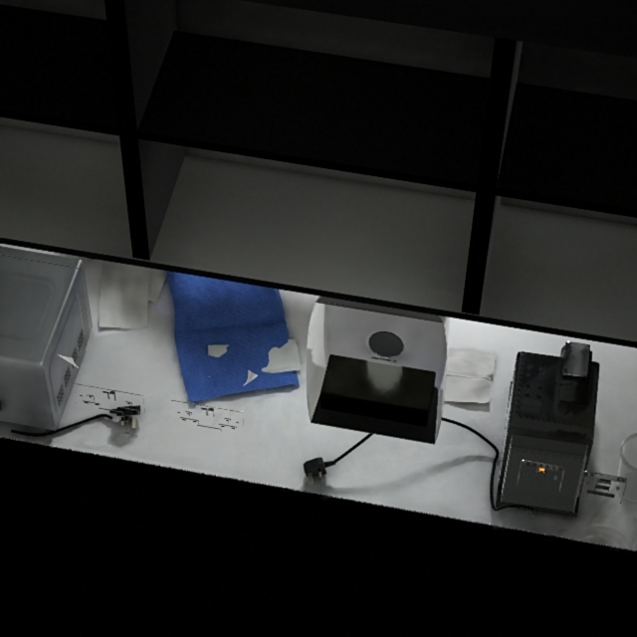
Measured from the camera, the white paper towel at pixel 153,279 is 4.1 metres away.
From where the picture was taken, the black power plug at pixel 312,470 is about 3.7 metres away.
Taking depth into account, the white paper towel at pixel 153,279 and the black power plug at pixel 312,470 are 0.6 metres apart.
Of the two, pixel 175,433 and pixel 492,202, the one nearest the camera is pixel 492,202.
